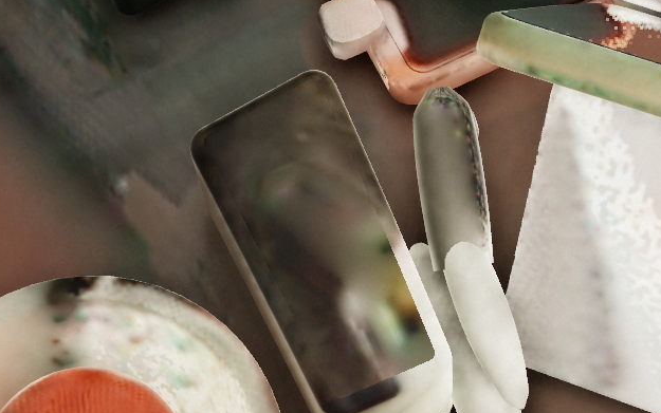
Query: Give me the depth of the cased phone at (654, 47). Measure in centimetres. No need to be exact. Format: JSON
Result: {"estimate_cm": 42}
Query: Depth of point (280, 74) from the viewer, in centimetres? No need to be exact. Format: JSON
Result: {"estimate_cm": 55}
Query: Point (201, 212) is how far from the camera, in centimetres? No need to be exact. Format: JSON
Result: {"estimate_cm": 54}
Query: the depth at point (278, 23), in centimetres? No need to be exact. Format: JSON
Result: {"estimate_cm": 56}
